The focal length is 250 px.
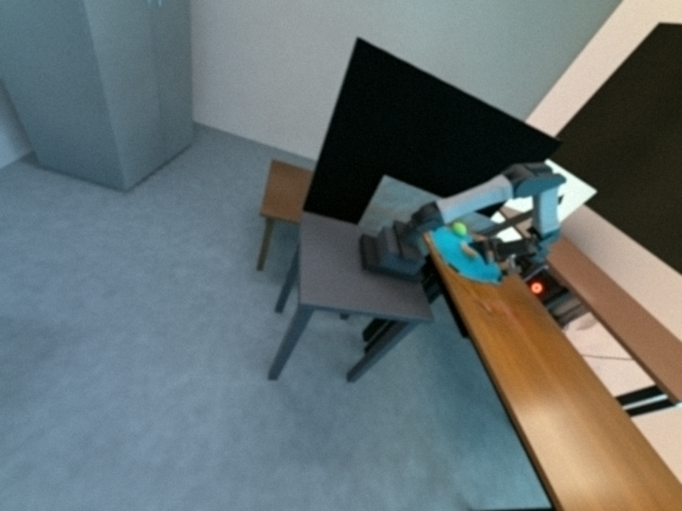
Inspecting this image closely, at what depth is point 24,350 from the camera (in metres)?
0.921

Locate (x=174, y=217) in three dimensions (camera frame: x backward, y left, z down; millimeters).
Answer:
(-1611, 1071, -247)

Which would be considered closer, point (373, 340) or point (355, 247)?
point (355, 247)

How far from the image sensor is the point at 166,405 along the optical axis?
959 millimetres

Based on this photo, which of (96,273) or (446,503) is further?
(96,273)

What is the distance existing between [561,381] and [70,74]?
2.305 m

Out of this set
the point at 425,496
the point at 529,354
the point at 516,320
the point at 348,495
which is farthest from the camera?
the point at 425,496

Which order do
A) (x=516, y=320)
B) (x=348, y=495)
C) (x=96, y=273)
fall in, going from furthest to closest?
(x=96, y=273)
(x=348, y=495)
(x=516, y=320)

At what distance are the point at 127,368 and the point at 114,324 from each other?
218 mm

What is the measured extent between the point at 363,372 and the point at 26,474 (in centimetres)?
113.9

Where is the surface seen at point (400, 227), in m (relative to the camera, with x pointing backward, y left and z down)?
(-0.909, -0.217, -0.101)

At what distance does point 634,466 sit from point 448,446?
0.771 metres

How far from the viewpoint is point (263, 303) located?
55.68 inches

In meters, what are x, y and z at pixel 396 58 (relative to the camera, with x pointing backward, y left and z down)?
(-0.883, -0.196, -0.695)

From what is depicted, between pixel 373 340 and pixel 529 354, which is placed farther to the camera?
pixel 373 340

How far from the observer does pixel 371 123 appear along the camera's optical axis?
3.368 feet

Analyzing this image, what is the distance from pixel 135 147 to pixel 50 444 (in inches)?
59.02

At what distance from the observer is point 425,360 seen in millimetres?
1547

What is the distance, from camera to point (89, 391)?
90.9 cm

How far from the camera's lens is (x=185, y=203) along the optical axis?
5.679ft

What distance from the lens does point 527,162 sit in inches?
48.14

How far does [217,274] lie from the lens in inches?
56.48

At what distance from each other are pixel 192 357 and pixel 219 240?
2.490ft
